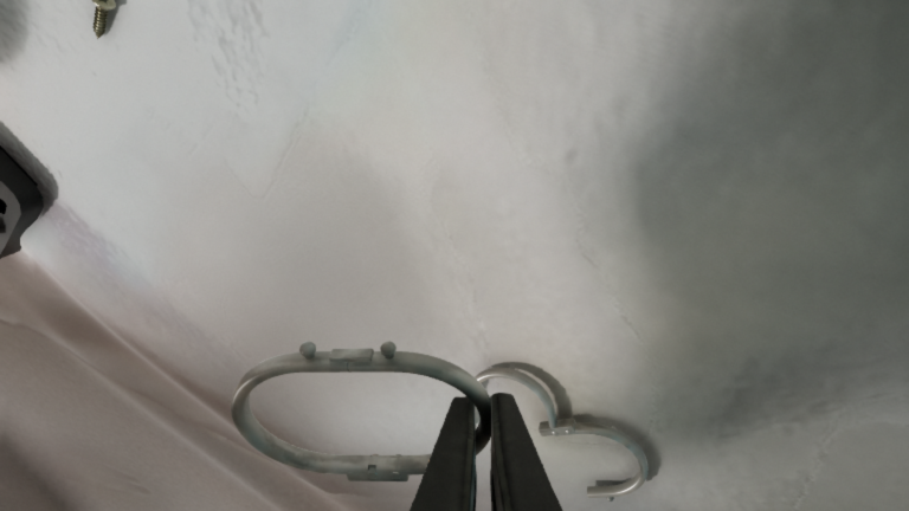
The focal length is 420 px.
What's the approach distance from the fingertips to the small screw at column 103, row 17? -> 11.1 cm
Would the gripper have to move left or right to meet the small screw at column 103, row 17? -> left
